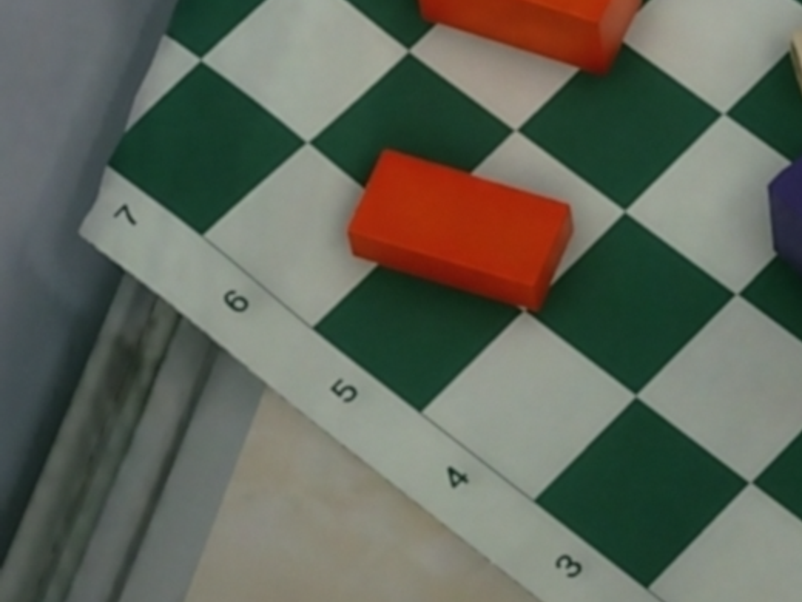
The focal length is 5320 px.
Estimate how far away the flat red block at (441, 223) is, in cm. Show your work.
Real span ~ 5.2 cm
Endpoints: (361, 200), (561, 259)
Span in pixels = sqrt((561 - 361)**2 + (259 - 200)**2) = 209 px
Distance = focal length * real span / span in pixels = 5320 * 5.2 / 209 = 132.4 cm
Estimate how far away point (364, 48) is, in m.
1.363
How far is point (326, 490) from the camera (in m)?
1.297
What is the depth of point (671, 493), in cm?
129.0
